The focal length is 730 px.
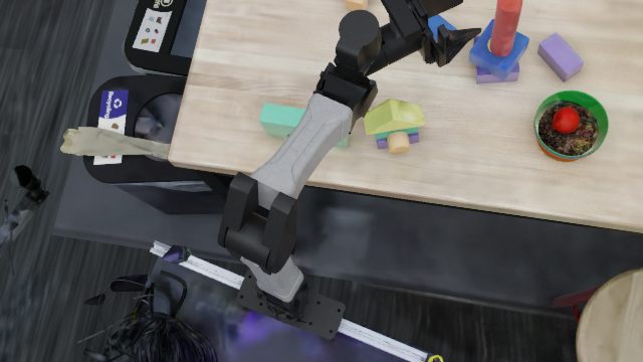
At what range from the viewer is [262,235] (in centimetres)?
98.0

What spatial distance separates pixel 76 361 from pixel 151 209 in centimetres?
53.4

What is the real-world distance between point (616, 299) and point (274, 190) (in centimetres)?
88.3

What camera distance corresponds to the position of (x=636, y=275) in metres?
1.502

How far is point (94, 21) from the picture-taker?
2679 mm

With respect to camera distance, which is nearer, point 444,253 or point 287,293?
point 287,293

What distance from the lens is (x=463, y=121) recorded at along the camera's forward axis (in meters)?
1.330

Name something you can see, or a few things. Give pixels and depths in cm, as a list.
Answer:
- green bowl (559, 98): 126.2 cm
- blue block (480, 51): 128.5 cm
- yellow triangular block (375, 120): 125.3 cm
- red cylinder (503, 24): 117.4 cm
- purple block (569, 63): 129.1 cm
- red toy (571, 121): 123.2 cm

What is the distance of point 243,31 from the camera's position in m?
1.450

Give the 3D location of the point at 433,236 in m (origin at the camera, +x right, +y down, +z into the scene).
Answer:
(0.349, 0.174, 2.280)

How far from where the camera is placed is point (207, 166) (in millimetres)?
1381

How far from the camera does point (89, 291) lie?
7.824 ft

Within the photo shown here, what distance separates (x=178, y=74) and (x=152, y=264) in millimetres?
707

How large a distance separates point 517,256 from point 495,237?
3.42 inches

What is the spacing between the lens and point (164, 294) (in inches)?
56.35

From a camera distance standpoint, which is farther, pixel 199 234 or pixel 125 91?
pixel 199 234

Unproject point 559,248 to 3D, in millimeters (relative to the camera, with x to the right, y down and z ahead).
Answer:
(721, 206, 2216)

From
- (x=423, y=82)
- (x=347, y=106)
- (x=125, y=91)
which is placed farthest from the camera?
(x=125, y=91)
